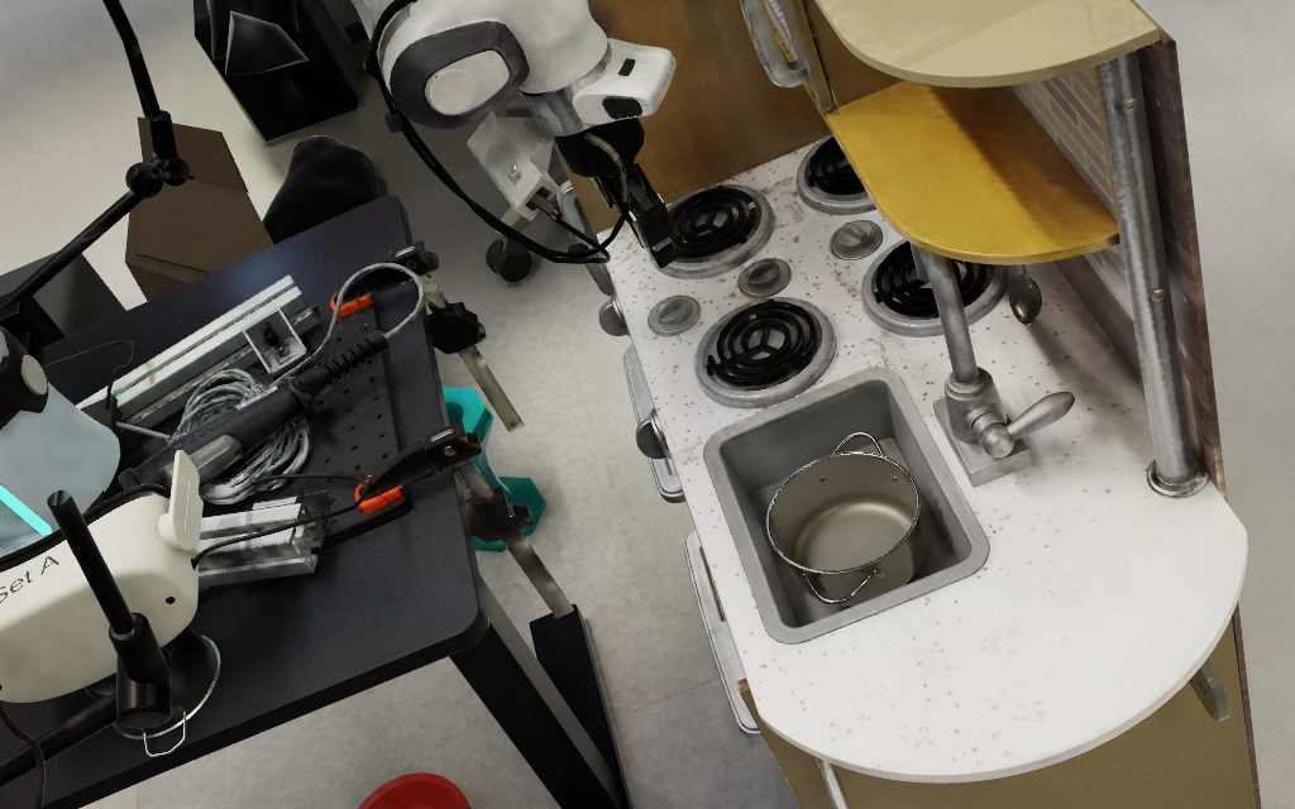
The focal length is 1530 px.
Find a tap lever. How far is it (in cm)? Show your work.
Location: (992, 422)
Edges: (980, 444), (1058, 391)
Span in the image = √((1058 − 980)² + (444 − 391)²) = 94 px
Actual span ≈ 7.3 cm
Depth = focal length × actual span ÷ span in the image = 1530 × 7.3 ÷ 94 = 118.8 cm
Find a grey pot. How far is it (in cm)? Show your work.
Location: (834, 537)
Edges: (790, 570), (915, 481)
Span in the image = √((915 − 790)² + (570 − 481)²) = 153 px
Actual span ≈ 12.7 cm
Depth = focal length × actual span ÷ span in the image = 1530 × 12.7 ÷ 153 = 127.0 cm
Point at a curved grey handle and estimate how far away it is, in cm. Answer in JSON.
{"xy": [765, 42], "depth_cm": 119.5}
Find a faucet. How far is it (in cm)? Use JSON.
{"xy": [930, 272], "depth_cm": 115.2}
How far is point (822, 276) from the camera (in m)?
1.468
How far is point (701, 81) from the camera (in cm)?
154.1
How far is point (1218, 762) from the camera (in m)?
1.407
